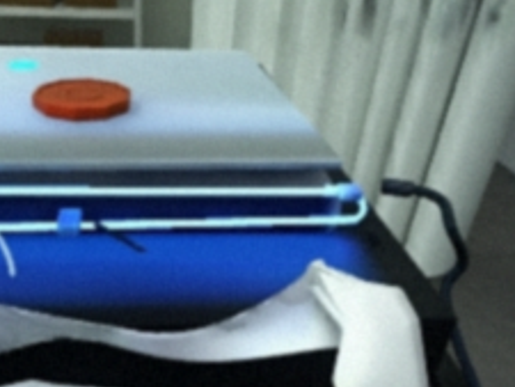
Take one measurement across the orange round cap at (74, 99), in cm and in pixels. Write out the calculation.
Physical span ≈ 6.1 cm
Edge pixels: (32, 99), (130, 99)
Span in pixels = 130 − 32 = 98 px
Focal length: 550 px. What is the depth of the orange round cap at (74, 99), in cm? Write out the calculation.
Distance from the camera = focal length × physical span ÷ span in pixels = 550 × 6.1 ÷ 98 = 34.2 cm
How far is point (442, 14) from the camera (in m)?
1.313
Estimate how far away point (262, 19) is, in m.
1.518
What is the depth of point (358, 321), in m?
0.224
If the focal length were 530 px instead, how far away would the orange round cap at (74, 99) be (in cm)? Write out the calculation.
Distance from the camera = focal length × physical span ÷ span in pixels = 530 × 6.1 ÷ 98 = 33.0 cm
